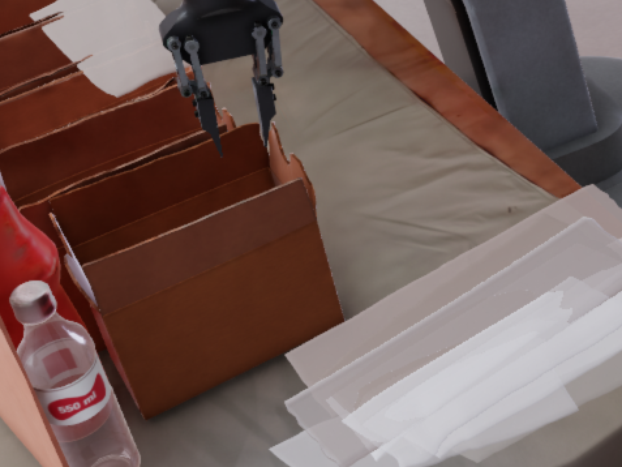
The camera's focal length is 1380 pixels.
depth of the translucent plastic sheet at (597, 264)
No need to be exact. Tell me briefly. I'd say 1.3 m.
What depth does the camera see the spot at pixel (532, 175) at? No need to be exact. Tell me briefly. Depth: 1.5 m.
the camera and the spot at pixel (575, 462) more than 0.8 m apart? Yes.
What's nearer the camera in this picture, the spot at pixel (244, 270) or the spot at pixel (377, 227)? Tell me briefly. Going with the spot at pixel (244, 270).
